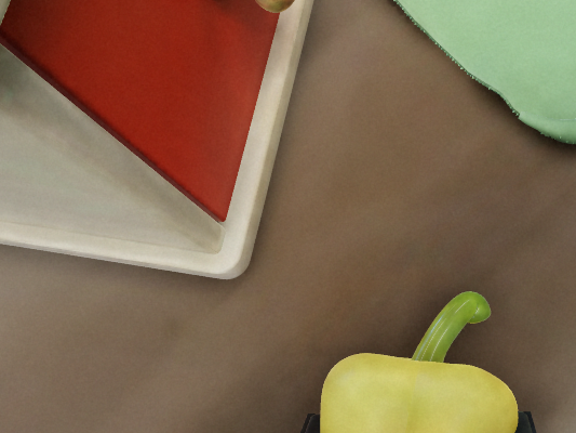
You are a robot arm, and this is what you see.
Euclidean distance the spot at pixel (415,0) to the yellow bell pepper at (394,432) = 16cm
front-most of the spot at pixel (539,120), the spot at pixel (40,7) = the spot at pixel (40,7)
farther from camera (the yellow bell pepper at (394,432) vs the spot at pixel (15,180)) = the spot at pixel (15,180)
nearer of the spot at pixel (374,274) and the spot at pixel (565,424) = the spot at pixel (565,424)
